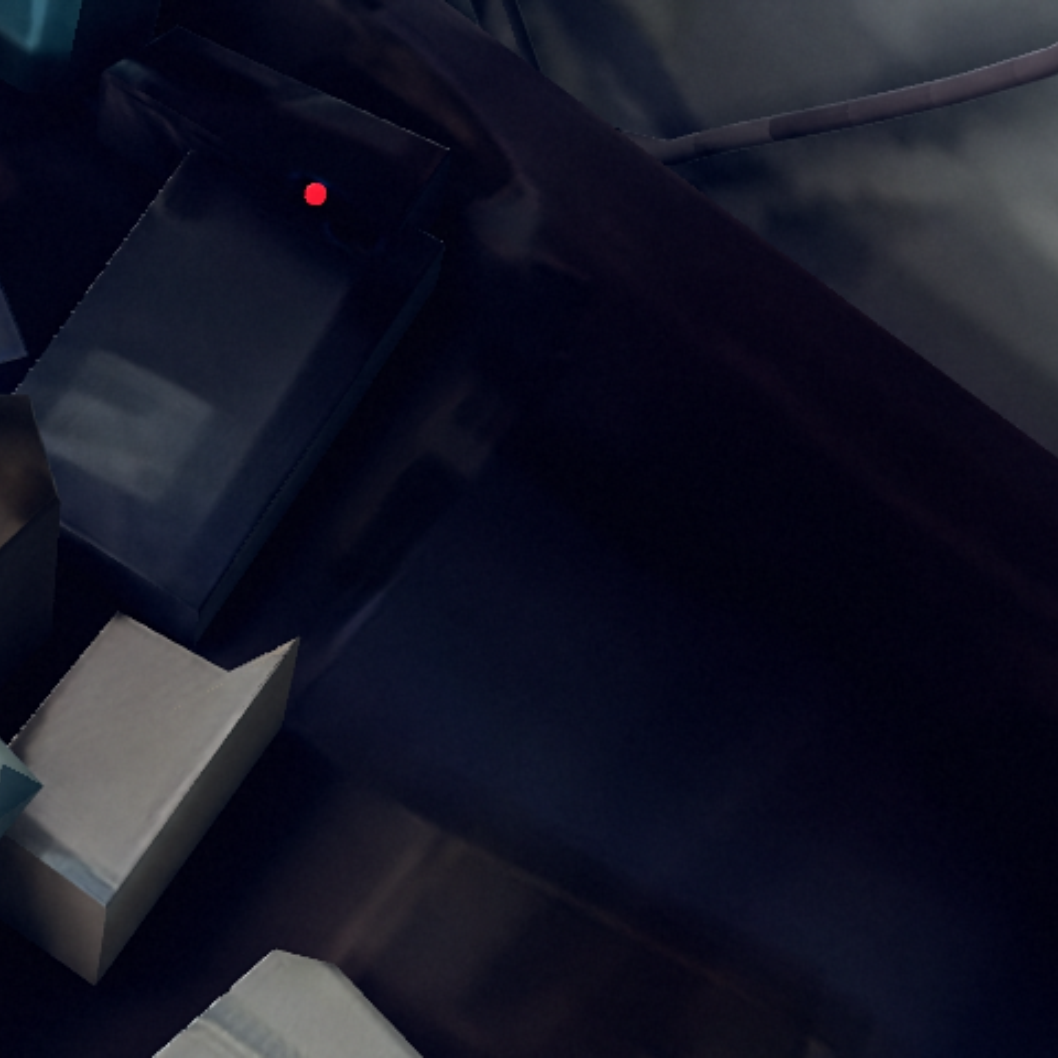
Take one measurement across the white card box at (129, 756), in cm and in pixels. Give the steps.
Real size ≈ 8.4 cm
Edges: (9, 925), (201, 657)
Apparent size = sqrt((201 - 9)^2 + (925 - 657)^2) = 330 px
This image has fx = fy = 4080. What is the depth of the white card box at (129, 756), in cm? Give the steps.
Distance from the camera = focal length * real size / apparent size = 4080 * 8.4 / 330 = 103.9 cm
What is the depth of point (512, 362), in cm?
115.4
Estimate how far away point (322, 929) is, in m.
1.05
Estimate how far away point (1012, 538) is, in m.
1.15
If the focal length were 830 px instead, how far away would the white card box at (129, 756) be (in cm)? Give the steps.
Distance from the camera = focal length * real size / apparent size = 830 * 8.4 / 330 = 21.1 cm
